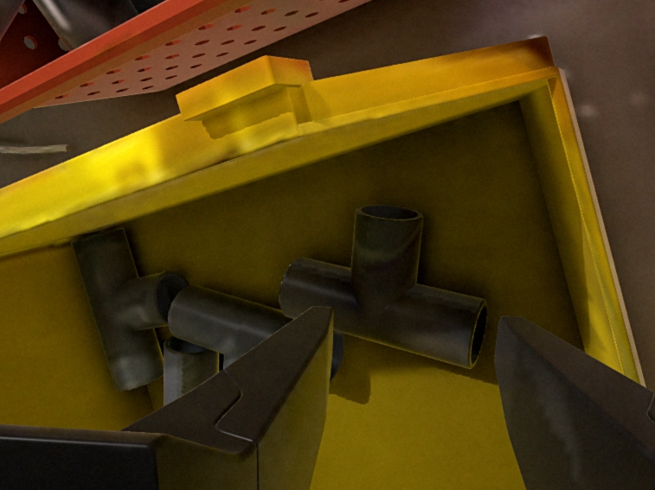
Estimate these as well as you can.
What two moves in the plane normal to the approach direction would put the TCP in line with point <91, 407> (cm)? Answer in a sentence.
Answer:
To point right at point <91, 407>, I need to shift 12.2 centimeters to the left and 8.8 centimeters down.
I need to line up with the tee located at <379, 266>. How far sideways (cm)? Answer in a sentence.
Answer:
The side offset from the fingertips to the tee located at <379, 266> works out to 0.6 centimeters to the left.
Which way, and how far, should the hand shift sideways to be centered on point <237, 247> (cm)? Answer in a sentence.
Answer:
The arm's lateral step to align the jaws with point <237, 247> is 6.0 centimeters to the left.
Report the distance the tee located at <379, 266> lies ahead of the fingertips along the gripper's heading. Report lengths in cm. Answer in a sentence.
Answer:
Along the gripper's pointing direction, the tee located at <379, 266> lies ahead of the fingertips by 5.9 centimeters.
Point <237, 247> is how far from the camera (cm)? Answer in a sentence.
Answer:
Relative to the camera, point <237, 247> sits at a depth of 21.8 centimeters.
